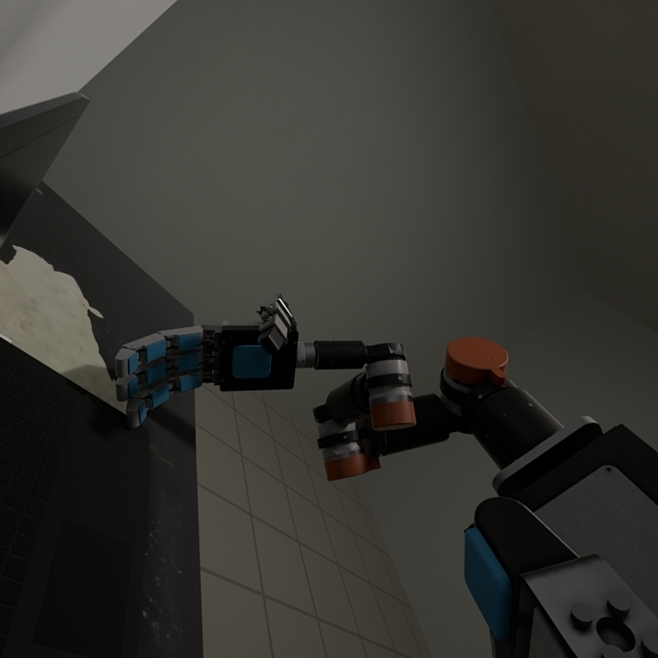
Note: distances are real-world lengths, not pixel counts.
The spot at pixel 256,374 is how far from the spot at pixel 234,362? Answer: 0.040 m
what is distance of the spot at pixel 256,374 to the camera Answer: 0.659 m
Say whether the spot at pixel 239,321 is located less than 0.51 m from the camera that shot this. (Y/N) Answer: N
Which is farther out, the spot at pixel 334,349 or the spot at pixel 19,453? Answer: the spot at pixel 334,349
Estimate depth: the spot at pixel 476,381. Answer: 0.870 m
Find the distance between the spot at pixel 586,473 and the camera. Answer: 0.617 m
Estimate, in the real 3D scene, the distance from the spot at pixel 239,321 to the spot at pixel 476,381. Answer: 0.490 m
